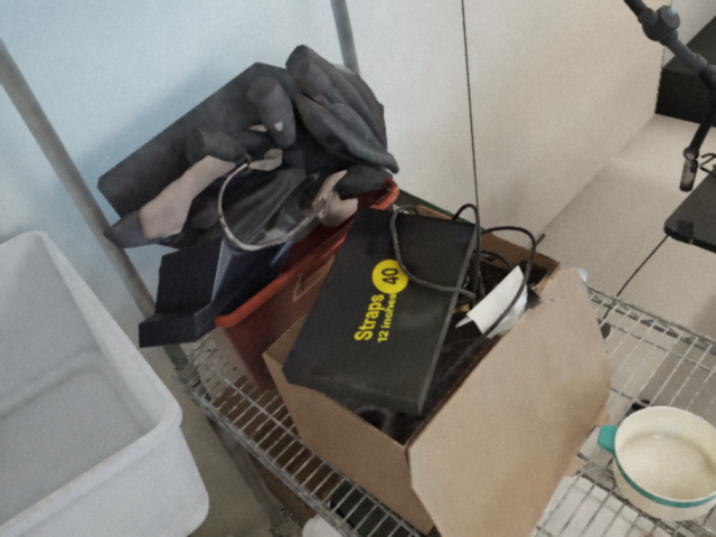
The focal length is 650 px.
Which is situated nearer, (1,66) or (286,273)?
(1,66)

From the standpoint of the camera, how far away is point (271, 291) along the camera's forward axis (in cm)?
87.7

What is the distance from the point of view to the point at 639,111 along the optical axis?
239.9 centimetres

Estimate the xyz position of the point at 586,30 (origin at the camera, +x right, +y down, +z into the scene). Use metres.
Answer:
(0.659, -0.685, 1.865)

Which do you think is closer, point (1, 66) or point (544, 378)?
point (1, 66)

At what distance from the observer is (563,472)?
0.82 metres

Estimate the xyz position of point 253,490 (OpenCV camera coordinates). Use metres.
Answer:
(-0.218, 0.462, 1.348)

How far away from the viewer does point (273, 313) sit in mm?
922

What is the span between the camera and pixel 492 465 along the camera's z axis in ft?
2.46

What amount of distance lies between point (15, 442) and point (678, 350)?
1.59 m

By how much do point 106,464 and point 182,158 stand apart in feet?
1.39

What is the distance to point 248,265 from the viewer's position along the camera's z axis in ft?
2.81

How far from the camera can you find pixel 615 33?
2006 millimetres

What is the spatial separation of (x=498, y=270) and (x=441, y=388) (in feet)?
0.60

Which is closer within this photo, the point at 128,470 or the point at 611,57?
the point at 128,470

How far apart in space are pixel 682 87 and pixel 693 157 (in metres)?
1.47

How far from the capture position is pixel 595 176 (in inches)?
91.69
